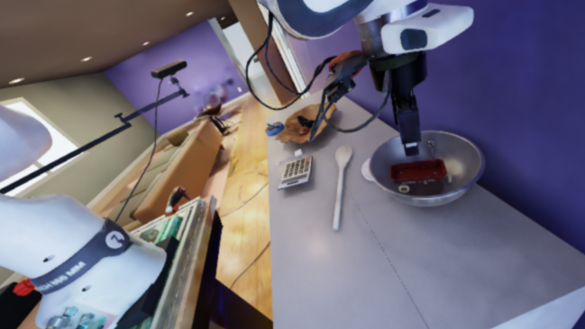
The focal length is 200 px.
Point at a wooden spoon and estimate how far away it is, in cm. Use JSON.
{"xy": [344, 152], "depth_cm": 63.7}
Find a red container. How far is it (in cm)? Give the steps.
Location: (437, 169)
Edges: (397, 184), (442, 160)
Span in the image = sqrt((442 - 397)^2 + (184 - 160)^2) = 51 px
Physical span: about 10.1 cm
Distance from the camera = focal length * physical span / span in the image = 200 * 10.1 / 51 = 39.6 cm
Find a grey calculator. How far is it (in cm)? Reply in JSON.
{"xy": [288, 178], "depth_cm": 62.6}
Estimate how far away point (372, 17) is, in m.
0.247
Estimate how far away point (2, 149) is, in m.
0.297
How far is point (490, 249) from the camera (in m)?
0.303
